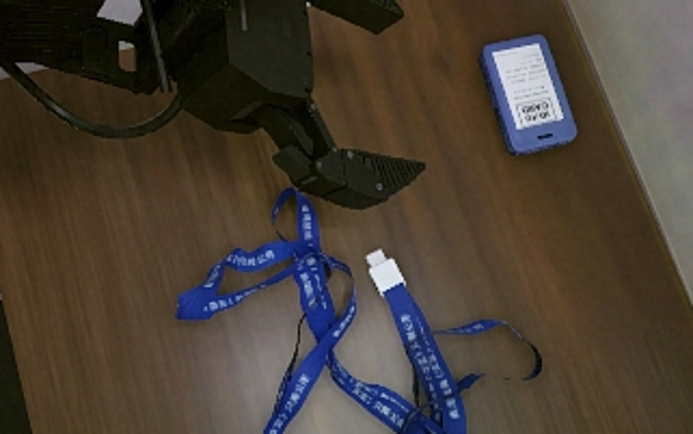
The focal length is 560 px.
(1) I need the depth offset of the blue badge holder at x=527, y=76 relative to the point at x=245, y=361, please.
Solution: 7.9 cm
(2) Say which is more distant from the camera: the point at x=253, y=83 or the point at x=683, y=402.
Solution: The point at x=683, y=402
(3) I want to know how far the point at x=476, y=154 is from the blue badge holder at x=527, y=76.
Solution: 9.1 cm
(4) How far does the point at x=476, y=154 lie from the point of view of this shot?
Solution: 54.8 cm
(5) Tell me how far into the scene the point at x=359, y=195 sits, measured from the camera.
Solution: 33.4 cm
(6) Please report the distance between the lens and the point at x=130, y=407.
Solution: 45.8 cm
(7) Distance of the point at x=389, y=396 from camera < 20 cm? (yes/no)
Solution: No
